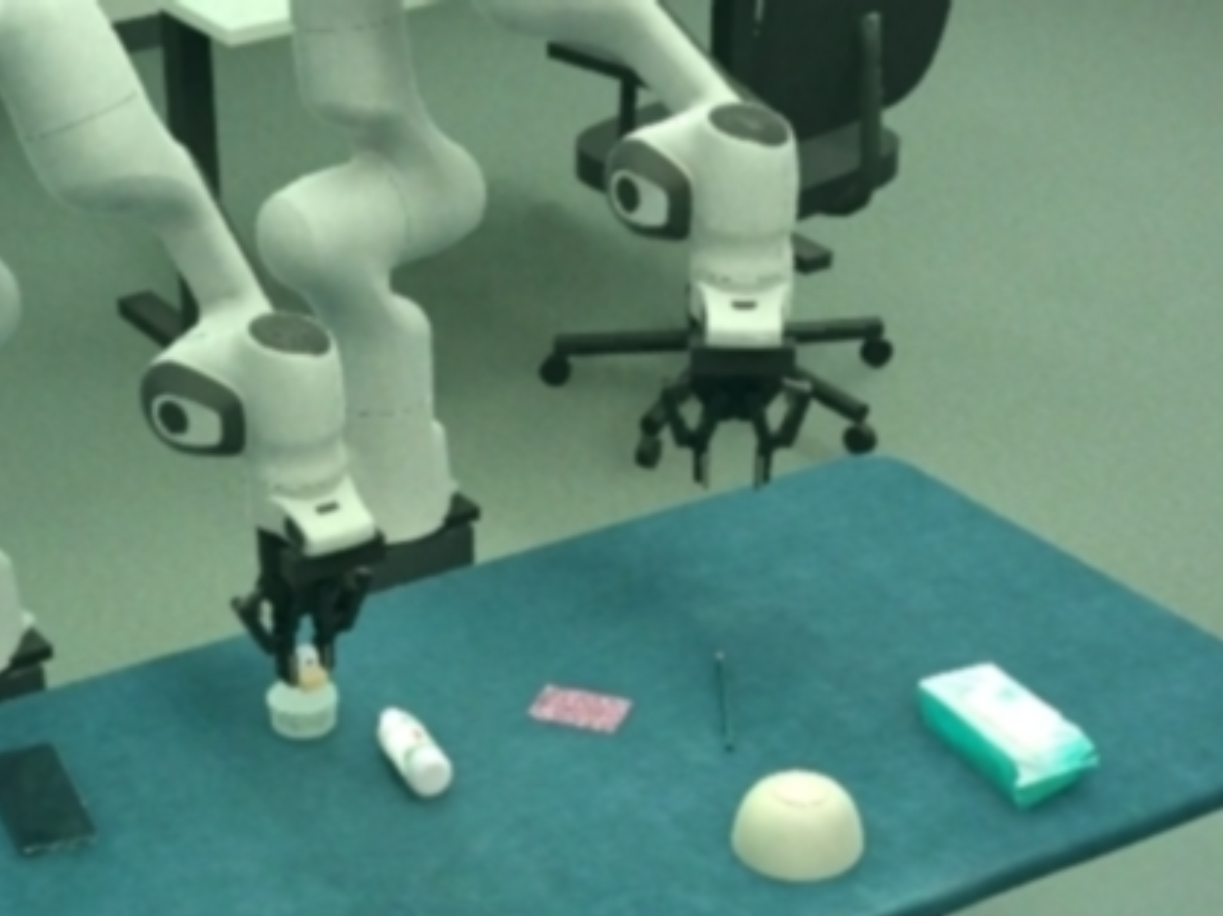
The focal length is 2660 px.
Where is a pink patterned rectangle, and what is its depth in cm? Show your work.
Location: (551, 706)
Endpoints: (535, 700), (625, 716)
Apparent size = sqrt((625 - 535)**2 + (716 - 700)**2) = 91 px
Physical size ~ 8.7 cm
Depth = focal length * physical size / apparent size = 2660 * 8.7 / 91 = 254.3 cm
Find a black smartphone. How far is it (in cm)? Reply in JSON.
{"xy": [42, 791], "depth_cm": 237.0}
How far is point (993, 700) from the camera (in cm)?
240.6
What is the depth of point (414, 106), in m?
2.57
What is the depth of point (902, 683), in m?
2.52
